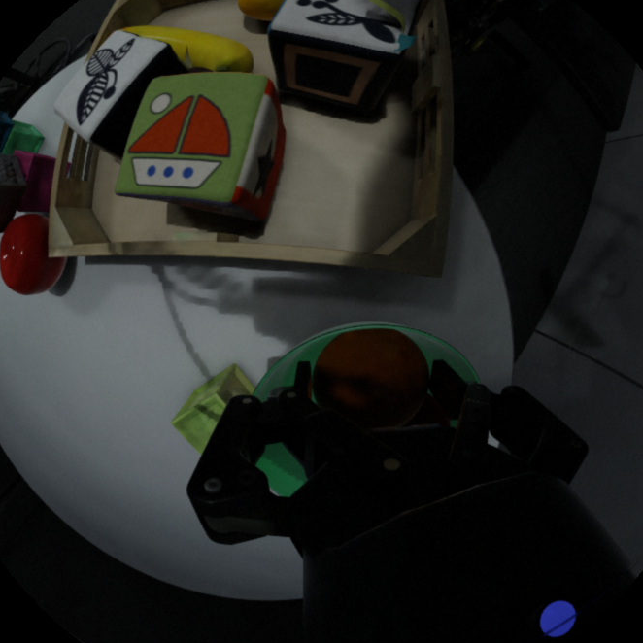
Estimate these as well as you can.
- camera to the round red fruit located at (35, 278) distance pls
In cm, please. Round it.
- That's 15 cm.
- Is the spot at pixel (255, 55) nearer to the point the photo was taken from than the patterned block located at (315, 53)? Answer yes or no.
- No.
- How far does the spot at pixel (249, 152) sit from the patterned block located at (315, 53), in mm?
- It comes to 77 mm.
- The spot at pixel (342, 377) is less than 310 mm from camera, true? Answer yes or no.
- Yes.
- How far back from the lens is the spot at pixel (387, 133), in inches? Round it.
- Estimated at 7 in.
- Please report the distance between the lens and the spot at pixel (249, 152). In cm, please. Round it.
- Approximately 11 cm.
